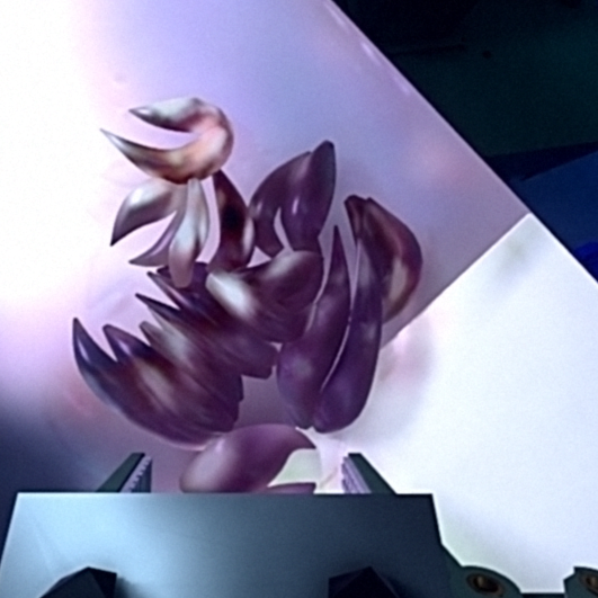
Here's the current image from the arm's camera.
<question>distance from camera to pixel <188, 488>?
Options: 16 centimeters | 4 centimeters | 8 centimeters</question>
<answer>16 centimeters</answer>
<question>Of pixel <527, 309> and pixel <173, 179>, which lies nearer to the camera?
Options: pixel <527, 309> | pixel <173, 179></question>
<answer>pixel <173, 179></answer>
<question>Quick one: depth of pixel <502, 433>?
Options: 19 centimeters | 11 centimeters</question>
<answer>19 centimeters</answer>
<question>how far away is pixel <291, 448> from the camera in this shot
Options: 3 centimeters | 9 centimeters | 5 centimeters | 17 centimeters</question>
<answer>17 centimeters</answer>
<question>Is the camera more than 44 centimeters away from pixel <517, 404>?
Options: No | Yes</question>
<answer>No</answer>
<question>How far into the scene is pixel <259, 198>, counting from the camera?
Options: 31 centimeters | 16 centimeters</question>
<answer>16 centimeters</answer>
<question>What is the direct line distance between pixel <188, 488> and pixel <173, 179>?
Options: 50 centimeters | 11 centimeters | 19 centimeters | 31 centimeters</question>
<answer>11 centimeters</answer>
